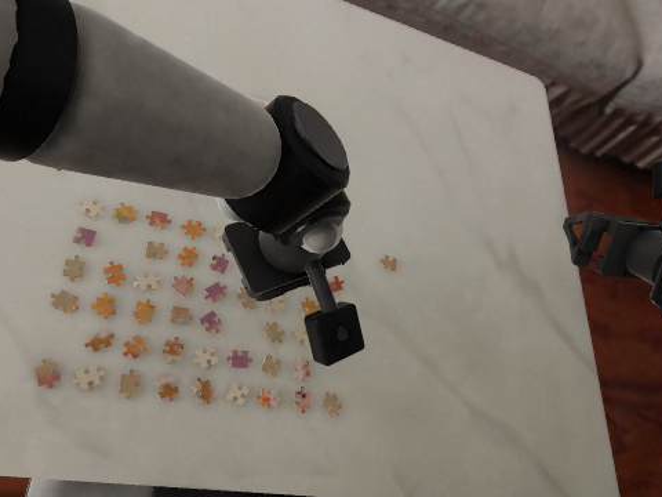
the spot at pixel column 643, row 272 z-depth: 24 inches
the spot at pixel column 142, row 113 z-depth: 8 inches
the spot at pixel column 299, row 359 z-depth: 23 inches
the spot at pixel column 98, row 135 z-depth: 8 inches
